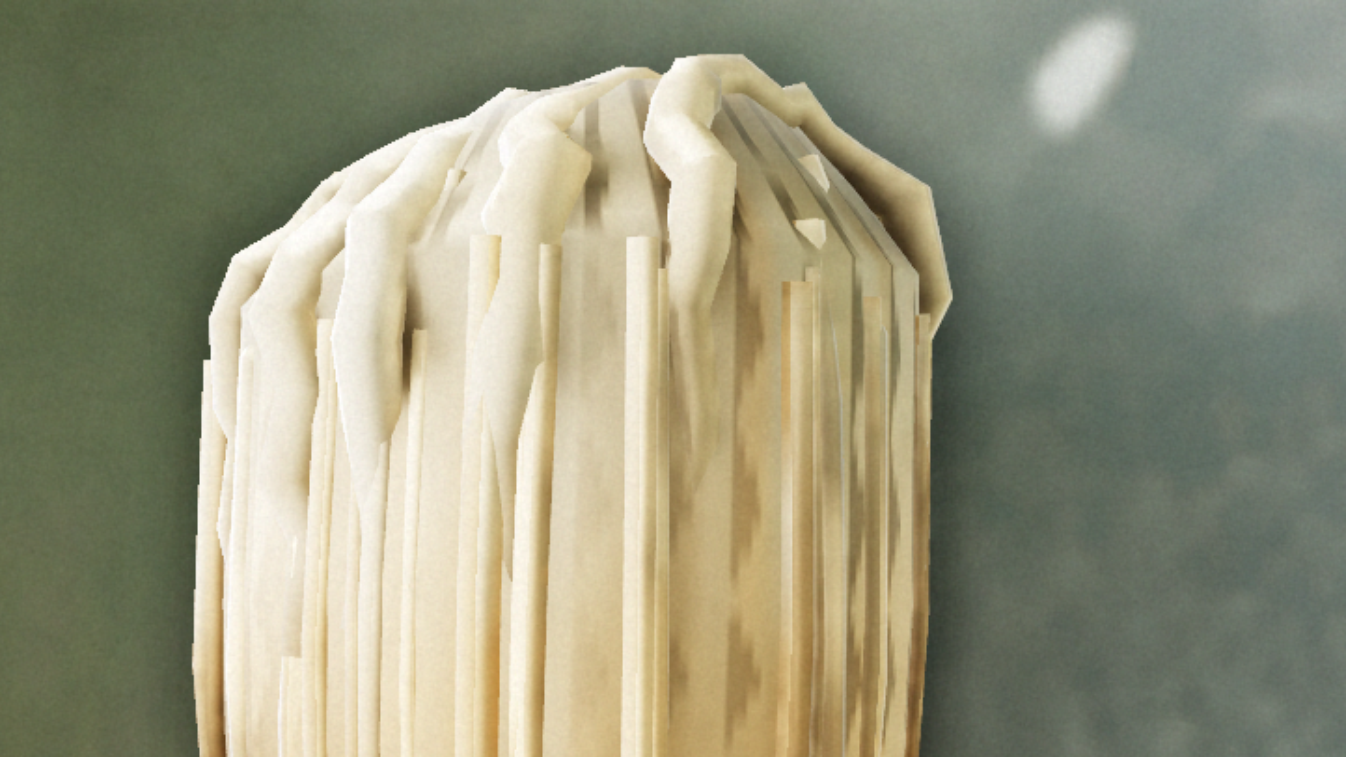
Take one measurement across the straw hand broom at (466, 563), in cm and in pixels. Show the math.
True size ≈ 3.8 cm
Opposite edges: (197, 554), (928, 579)
Size in the image = √((928 - 197)² + (579 - 554)²) = 731 px
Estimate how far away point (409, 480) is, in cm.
9.1
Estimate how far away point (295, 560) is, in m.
0.095
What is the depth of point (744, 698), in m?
0.093
